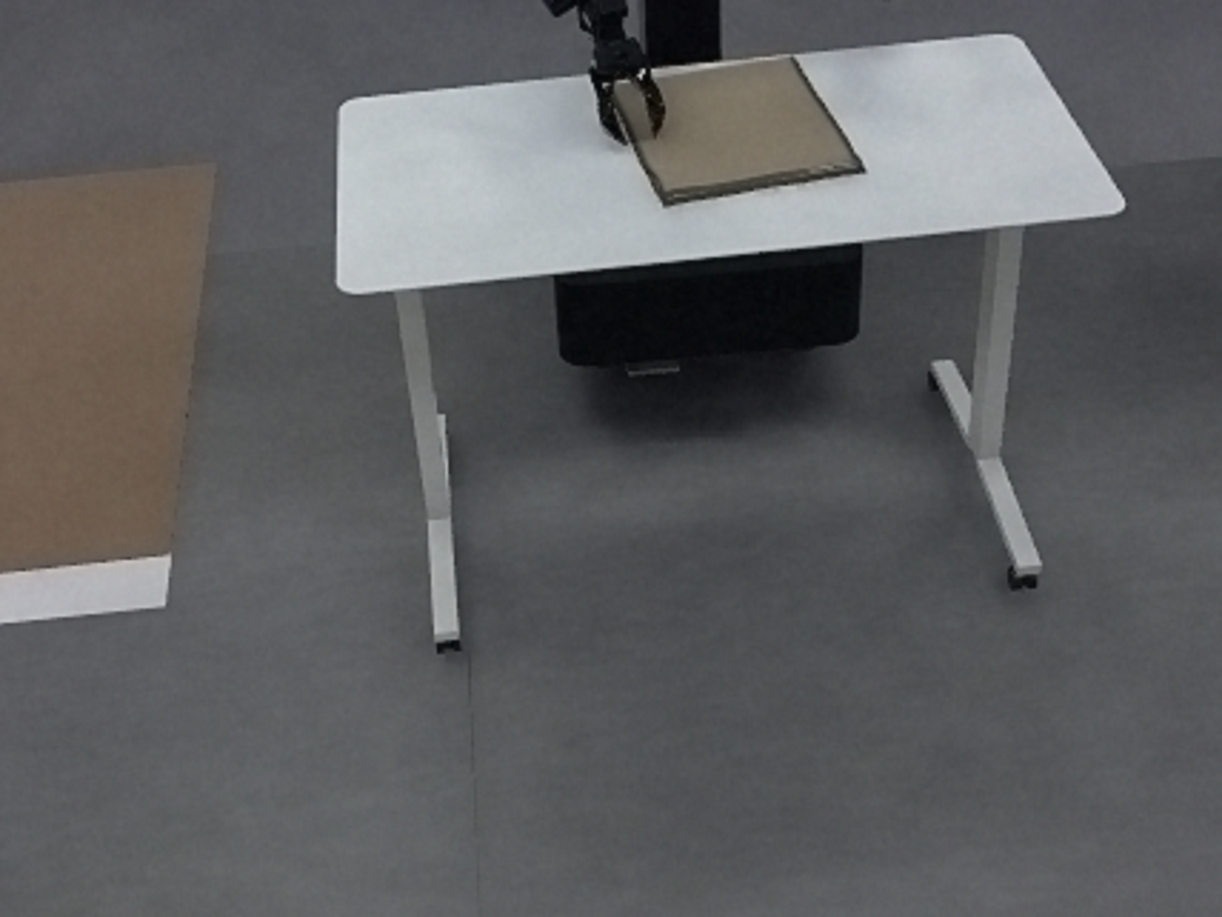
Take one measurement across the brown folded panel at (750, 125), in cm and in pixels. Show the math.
Actual span ≈ 33.5 cm
Opposite edges: (633, 146), (830, 112)
Span in the image = √((830 − 633)² + (146 − 112)²) = 200 px
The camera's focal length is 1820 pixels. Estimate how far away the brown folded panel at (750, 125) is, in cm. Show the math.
Distance from the camera = focal length × actual span / span in the image = 1820 × 33.5 / 200 = 304.9 cm
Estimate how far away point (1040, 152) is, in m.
2.872
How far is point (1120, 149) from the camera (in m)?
4.347
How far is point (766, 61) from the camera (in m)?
3.147
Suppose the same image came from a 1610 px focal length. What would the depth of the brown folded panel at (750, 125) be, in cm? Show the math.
Distance from the camera = focal length × actual span / span in the image = 1610 × 33.5 / 200 = 269.7 cm
